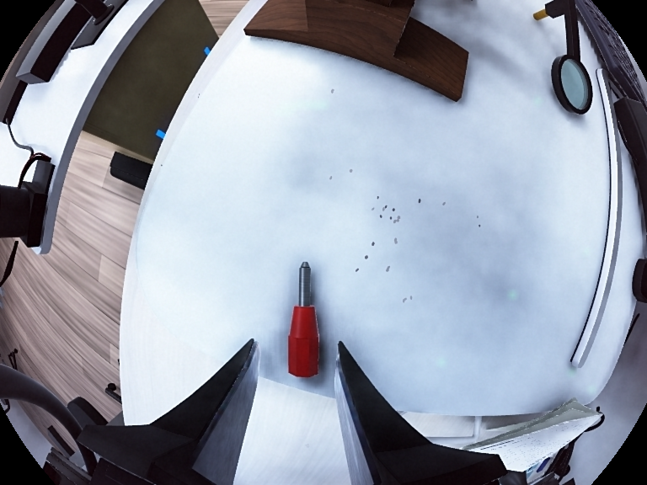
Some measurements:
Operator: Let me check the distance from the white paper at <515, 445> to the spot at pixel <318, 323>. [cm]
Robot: 19.1 cm
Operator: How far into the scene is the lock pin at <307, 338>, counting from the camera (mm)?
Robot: 97 mm
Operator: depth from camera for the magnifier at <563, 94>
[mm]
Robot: 95 mm
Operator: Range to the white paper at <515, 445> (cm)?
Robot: 10.4 cm
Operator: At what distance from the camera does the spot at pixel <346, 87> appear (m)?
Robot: 0.107 m
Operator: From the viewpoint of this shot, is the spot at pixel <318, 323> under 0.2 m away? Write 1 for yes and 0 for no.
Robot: 1
